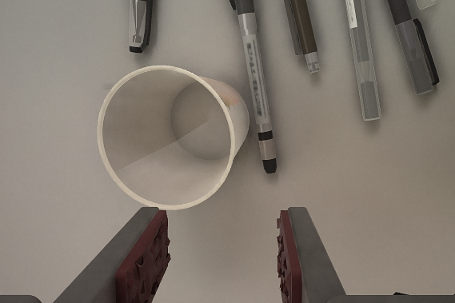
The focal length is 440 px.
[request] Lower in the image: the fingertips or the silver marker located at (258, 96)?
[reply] the fingertips
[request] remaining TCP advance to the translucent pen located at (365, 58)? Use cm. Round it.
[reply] 13
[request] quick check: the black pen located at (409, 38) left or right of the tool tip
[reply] right
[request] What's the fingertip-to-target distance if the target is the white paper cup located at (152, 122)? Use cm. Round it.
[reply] 15
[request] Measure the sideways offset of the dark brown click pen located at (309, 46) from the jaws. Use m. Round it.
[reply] 0.04 to the right
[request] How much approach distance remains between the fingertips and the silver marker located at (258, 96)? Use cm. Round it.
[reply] 14
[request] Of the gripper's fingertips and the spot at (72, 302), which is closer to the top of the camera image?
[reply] the gripper's fingertips
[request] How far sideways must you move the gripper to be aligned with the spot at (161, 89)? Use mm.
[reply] 44 to the left
